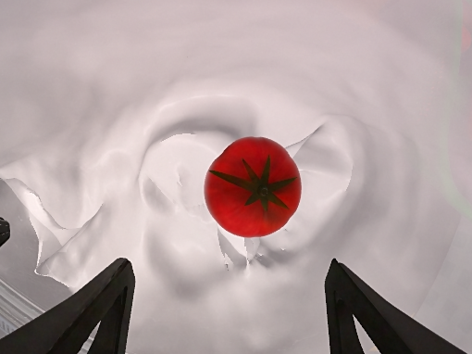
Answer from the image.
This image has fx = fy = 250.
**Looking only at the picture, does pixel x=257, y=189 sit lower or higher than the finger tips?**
Higher.

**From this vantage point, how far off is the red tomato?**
Around 16.7 cm.

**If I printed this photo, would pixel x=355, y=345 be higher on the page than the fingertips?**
No.

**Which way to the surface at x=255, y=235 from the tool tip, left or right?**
Right.

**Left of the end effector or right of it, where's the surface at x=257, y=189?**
Right.

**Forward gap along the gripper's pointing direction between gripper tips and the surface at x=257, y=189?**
Around 7.7 cm.

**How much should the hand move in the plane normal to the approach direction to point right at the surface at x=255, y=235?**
1.9 cm right, 4.5 cm down.

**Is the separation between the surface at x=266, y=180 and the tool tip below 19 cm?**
Yes.

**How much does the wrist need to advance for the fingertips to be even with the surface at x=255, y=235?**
Around 7.2 cm.

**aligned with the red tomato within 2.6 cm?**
Yes.

